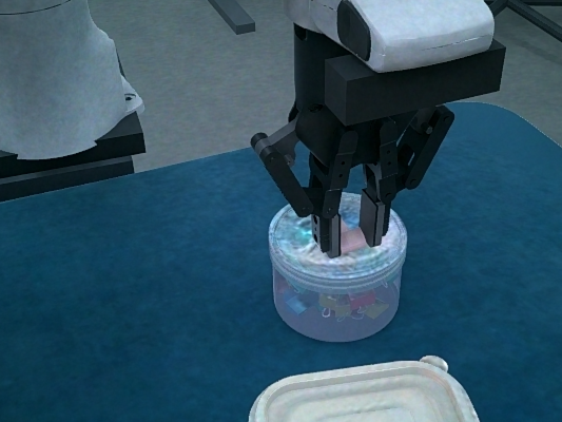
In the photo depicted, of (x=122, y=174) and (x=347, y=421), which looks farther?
(x=122, y=174)

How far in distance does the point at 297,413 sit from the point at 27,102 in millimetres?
431

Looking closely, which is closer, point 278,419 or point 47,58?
point 278,419

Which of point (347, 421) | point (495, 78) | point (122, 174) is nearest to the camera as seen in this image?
point (495, 78)

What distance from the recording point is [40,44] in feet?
2.318

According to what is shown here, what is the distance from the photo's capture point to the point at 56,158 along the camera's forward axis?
77.0 centimetres

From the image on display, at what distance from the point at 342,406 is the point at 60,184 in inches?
17.07

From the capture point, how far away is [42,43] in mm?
707

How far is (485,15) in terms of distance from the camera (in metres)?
0.381

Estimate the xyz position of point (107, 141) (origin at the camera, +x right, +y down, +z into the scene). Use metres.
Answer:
(-0.171, -0.068, 0.776)

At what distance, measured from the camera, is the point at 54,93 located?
73.3cm

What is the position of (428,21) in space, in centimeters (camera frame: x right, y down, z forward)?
(7.0, -8.9, 37.2)

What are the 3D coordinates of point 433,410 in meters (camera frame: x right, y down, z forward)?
(0.087, 0.113, 0.448)

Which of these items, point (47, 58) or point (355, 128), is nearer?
point (355, 128)

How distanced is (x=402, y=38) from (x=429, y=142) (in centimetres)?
15.4

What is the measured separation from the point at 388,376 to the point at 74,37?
0.442 meters

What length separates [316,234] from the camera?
533 millimetres

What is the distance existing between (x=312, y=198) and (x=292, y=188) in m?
0.023

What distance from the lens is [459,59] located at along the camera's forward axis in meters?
0.396

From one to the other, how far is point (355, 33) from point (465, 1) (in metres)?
0.055

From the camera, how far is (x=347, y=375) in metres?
0.467

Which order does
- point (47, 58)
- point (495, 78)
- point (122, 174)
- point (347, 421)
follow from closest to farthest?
point (495, 78) < point (347, 421) < point (47, 58) < point (122, 174)

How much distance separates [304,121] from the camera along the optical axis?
46.7 cm
